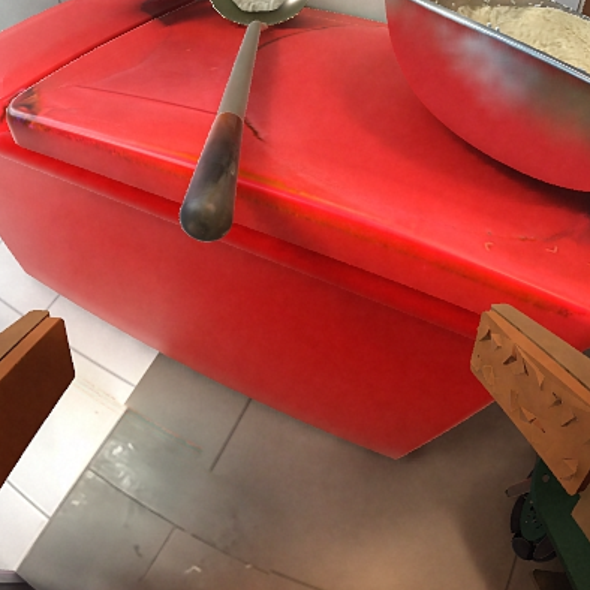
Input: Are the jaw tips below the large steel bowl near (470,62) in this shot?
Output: Yes.
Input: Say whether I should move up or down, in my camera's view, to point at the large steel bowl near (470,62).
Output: Should be up.
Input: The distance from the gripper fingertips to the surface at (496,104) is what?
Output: I estimate 10.2 inches.
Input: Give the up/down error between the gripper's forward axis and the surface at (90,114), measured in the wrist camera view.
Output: Looks like 2.6 inches up.
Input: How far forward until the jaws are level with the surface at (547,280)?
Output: 6.1 inches from the fingertips.
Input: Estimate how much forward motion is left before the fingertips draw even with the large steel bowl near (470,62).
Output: The large steel bowl near (470,62): 7.6 inches.
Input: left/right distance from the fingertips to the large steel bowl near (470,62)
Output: Probably 5.5 inches right.
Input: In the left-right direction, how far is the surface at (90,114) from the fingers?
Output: It comes to 6.4 inches left.
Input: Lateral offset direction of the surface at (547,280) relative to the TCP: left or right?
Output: Right, no doubt.
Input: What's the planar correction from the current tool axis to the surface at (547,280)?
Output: Go 7.6 inches right and 1.8 inches down.
